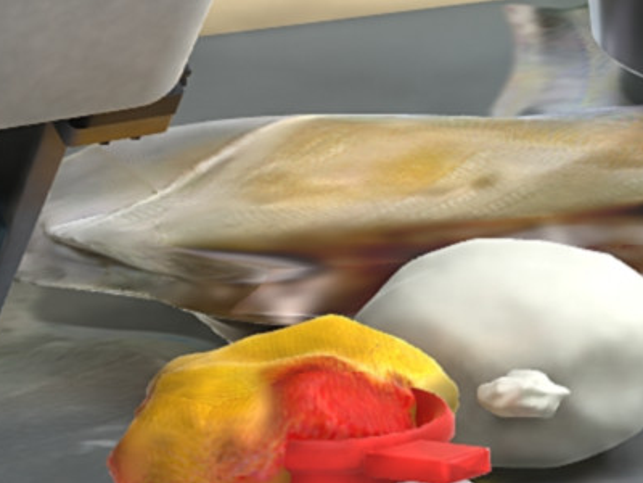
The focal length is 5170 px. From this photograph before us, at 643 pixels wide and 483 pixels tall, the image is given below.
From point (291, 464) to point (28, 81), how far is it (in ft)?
0.34

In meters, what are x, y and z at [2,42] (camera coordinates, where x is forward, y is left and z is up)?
(1.109, 0.068, 0.043)

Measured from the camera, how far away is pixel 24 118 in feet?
3.72

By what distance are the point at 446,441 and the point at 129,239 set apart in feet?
0.68

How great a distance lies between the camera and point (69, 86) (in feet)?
3.72

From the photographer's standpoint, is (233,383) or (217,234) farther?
(217,234)

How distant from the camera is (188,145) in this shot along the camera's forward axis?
4.628 feet

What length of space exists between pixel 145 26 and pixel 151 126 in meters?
0.04

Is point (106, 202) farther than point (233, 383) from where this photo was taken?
Yes

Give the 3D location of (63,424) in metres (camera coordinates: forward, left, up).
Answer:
(1.295, 0.065, -0.046)

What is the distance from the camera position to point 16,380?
4.393 feet

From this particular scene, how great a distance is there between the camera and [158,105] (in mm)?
1161

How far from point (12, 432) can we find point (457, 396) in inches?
5.56

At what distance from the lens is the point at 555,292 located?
4.011 ft

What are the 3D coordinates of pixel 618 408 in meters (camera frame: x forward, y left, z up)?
(1.223, -0.070, -0.039)

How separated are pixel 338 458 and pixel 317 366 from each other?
0.083ft

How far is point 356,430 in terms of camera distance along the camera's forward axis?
115.6 cm

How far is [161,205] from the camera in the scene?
4.504 ft

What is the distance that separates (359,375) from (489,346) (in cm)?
5.7

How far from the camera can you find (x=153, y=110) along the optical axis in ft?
3.81
